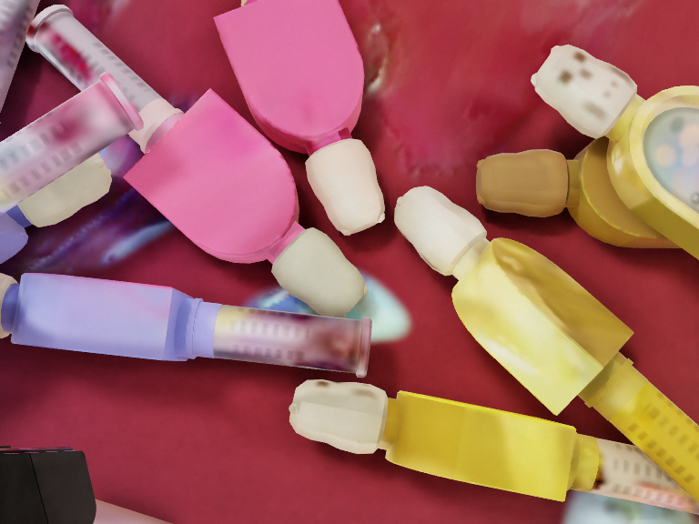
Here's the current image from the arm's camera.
Now find how far the point at (256,392) is from the yellow toy at (399,431).
A) 165 millimetres B) 67 millimetres C) 105 millimetres
B)
Looking at this photo, what's the depth of the pink toy at (284,56)?
A) 168 millimetres B) 630 millimetres C) 325 millimetres D) 87 millimetres
C)
Give me the depth of the yellow toy at (399,431).
A) 612 millimetres B) 299 millimetres
B)
What's the depth of the point at (578,498) in this frame?
A) 706 millimetres B) 331 millimetres C) 484 millimetres
B)
